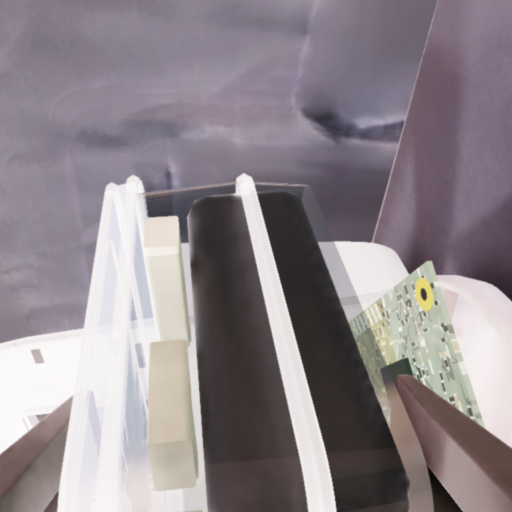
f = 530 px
**what depth is the spot at (396,309) at
Measure in cm. Roughly is fine. Number only.**
18

**tcp to the spot at (404,298) along the approach axis, how far
Measure in cm. Roughly is fine. Number only.**
6

**Would the gripper still be short of the spot at (436,344) after advancing 3 cm in the direction it points? Yes or no?**
yes

**My fingers vs the spot at (404,298): how far apart, left to right? Measure in cm. Roughly is fine.**
right 5

**Which way to the spot at (396,309) from the tool tip, left or right?**
right

